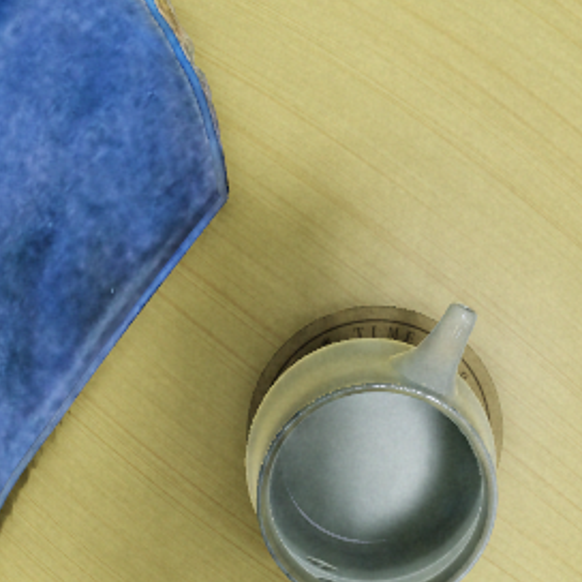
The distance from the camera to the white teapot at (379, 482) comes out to 189mm.
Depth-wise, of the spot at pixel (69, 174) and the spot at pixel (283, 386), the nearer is the spot at pixel (283, 386).
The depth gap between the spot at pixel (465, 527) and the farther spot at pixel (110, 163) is 45mm.
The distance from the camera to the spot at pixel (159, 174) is 216mm.
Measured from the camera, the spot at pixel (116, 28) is 207mm away.
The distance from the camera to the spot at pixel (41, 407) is 208mm.
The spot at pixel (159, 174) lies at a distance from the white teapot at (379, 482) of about 147mm.
